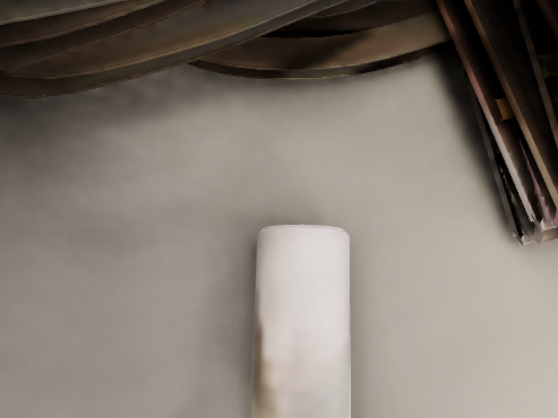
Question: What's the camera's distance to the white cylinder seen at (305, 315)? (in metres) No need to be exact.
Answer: 0.11 metres.

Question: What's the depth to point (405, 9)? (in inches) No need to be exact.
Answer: 6 inches.

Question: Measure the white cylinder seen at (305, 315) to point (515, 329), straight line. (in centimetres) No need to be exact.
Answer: 10 centimetres.

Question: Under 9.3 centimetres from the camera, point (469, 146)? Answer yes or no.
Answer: No.

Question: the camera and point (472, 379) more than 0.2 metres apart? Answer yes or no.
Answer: No.

